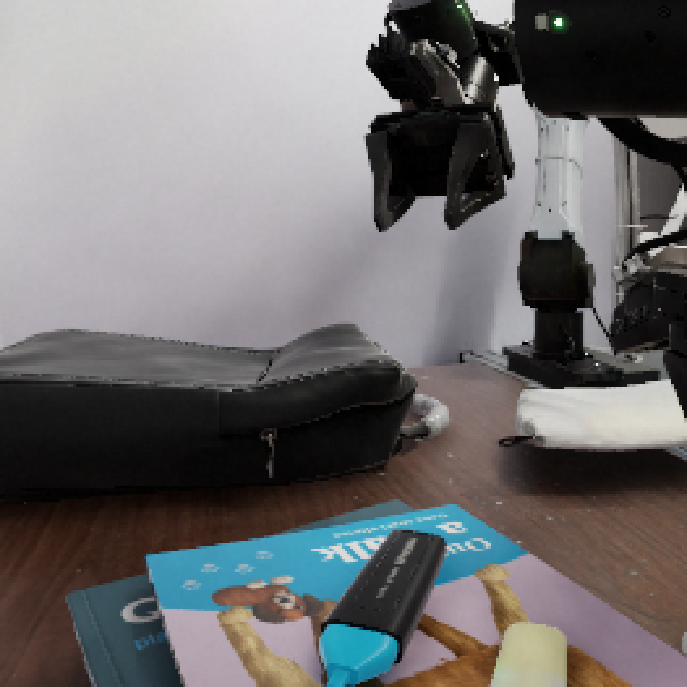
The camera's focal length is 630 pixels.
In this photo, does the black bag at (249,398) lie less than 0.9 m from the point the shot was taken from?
yes
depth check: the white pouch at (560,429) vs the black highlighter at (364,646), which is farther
the white pouch
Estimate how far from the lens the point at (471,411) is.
0.643 m
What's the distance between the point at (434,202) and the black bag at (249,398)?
0.605 m
